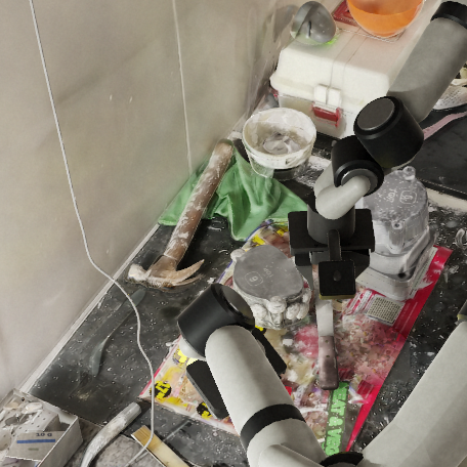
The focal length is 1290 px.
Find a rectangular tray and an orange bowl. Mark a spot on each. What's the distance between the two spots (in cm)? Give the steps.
Rectangular tray: pixel (57, 418), depth ≈ 164.3 cm
Orange bowl: pixel (367, 4), depth ≈ 208.7 cm
Offset in the image plane ≈ 73.7 cm
Depth offset = 208.7 - 164.3 = 44.4 cm
Distance = √(offset in the image plane² + depth offset²) = √(73.7² + 44.4²) = 86.0 cm
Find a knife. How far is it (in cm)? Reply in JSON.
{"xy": [331, 379], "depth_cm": 169.4}
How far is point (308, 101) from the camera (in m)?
2.059
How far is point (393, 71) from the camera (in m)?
2.003
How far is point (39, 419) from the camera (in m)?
1.635
